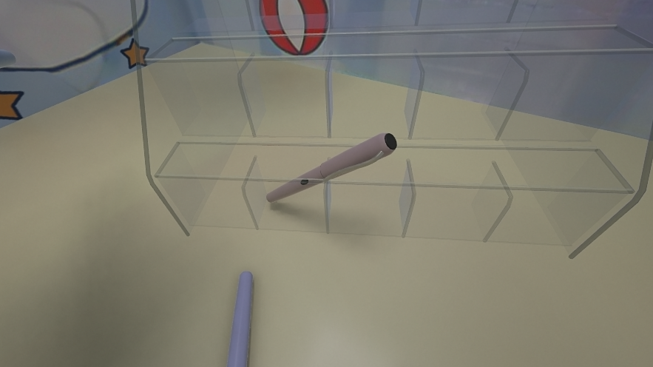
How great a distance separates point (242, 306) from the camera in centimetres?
18.9

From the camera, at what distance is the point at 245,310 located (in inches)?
7.40

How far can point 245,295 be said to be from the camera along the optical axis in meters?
0.19

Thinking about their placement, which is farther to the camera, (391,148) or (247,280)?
(247,280)

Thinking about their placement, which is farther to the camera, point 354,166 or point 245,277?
point 245,277

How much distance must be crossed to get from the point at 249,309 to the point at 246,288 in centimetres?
1.4

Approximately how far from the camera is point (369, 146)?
0.501 ft

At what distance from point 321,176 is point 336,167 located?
1.8cm

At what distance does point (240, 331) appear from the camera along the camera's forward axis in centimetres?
17.8

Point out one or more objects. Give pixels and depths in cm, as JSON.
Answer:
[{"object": "lavender fountain pen", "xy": [240, 324], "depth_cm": 18.0}, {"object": "pinkish purple fountain pen", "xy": [376, 144], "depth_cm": 14.9}]

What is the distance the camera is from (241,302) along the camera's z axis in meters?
0.19

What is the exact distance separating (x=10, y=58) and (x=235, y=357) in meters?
0.24

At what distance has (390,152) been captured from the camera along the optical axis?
14.9 cm

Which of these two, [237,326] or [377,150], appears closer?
[377,150]

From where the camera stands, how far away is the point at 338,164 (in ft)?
0.56

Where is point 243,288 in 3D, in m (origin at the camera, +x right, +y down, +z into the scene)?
(-0.060, 0.075, 0.198)

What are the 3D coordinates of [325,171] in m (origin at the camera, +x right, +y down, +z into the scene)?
(-0.001, -0.009, 0.182)
